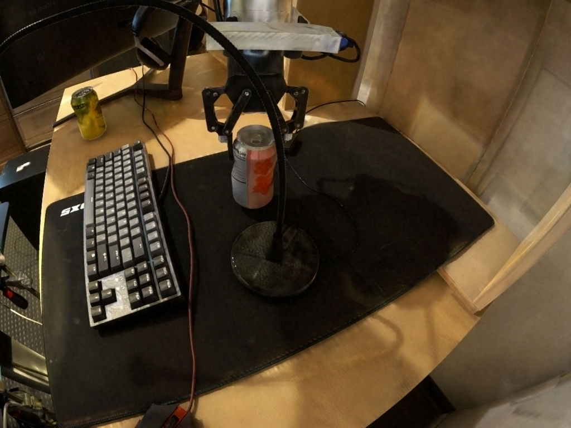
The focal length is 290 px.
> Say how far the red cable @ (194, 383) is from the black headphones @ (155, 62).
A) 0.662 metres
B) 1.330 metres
A
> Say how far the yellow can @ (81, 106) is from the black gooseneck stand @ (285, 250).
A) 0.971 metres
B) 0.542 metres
B
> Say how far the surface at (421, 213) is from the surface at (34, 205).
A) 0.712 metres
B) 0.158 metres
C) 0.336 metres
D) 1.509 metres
D
